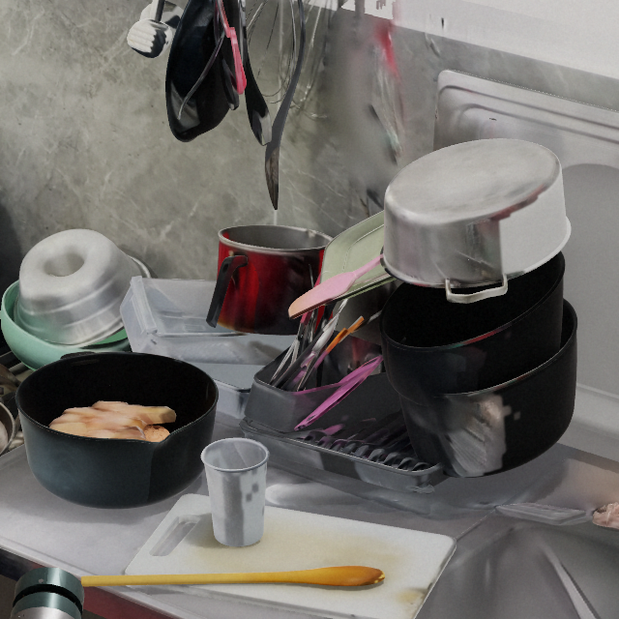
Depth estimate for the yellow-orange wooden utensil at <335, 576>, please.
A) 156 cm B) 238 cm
B
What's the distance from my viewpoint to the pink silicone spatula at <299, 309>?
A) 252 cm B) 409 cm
A
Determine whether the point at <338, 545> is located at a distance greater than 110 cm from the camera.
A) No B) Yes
B
